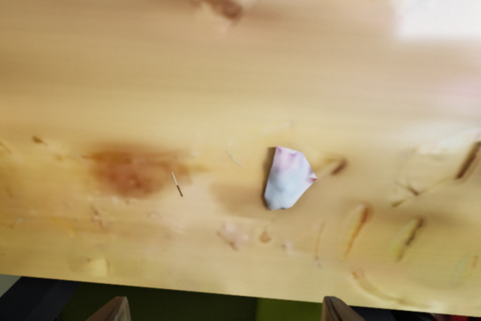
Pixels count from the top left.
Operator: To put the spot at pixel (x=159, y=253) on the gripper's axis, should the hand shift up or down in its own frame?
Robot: In gripper coordinates, pointing straight at the spot at pixel (x=159, y=253) requires the gripper to move down.
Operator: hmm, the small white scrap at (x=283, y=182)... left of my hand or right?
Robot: In the photo, the small white scrap at (x=283, y=182) is found to the right of the gripper.
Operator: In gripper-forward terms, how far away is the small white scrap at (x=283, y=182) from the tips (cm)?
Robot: Depth-wise, along the approach, the small white scrap at (x=283, y=182) lies in front of the fingers by 14.2cm.
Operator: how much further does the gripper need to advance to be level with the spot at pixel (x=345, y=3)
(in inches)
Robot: Ignoring sideways offset, the spot at pixel (x=345, y=3) is ahead of the fingertips along the tool axis by 6.4in.
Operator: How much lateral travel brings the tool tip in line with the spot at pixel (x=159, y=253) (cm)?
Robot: To be in line with the spot at pixel (x=159, y=253), the fingertips should slide 4.8cm to the left.
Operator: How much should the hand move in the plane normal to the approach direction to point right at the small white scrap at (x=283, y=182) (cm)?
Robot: The alignment correction needed for the small white scrap at (x=283, y=182) in the end effector's frame is 3.8cm to the right and 2.8cm down.
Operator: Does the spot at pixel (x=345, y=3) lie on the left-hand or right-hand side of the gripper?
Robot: Relative to my fingers, the spot at pixel (x=345, y=3) is on my right.
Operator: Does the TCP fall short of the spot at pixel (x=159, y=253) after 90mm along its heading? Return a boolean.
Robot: True
